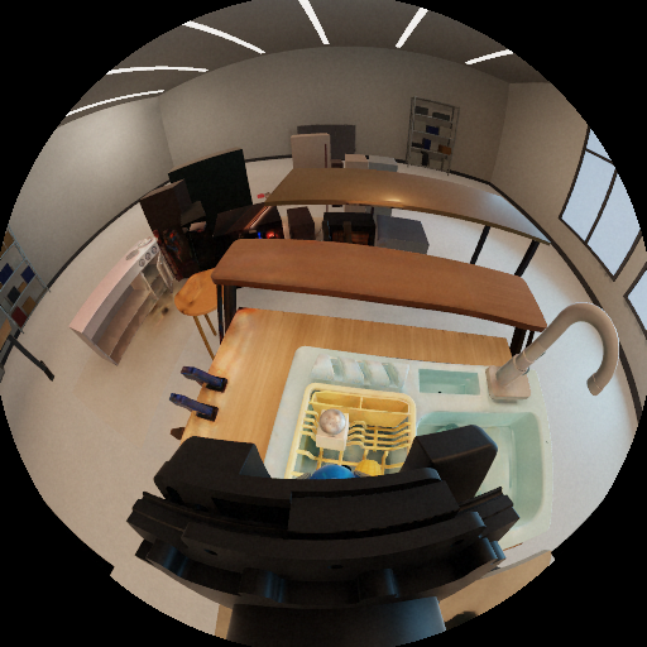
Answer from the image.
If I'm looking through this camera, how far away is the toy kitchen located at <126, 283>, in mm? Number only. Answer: 1228
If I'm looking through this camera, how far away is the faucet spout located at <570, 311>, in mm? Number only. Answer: 126
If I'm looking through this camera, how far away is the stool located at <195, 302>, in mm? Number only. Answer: 904
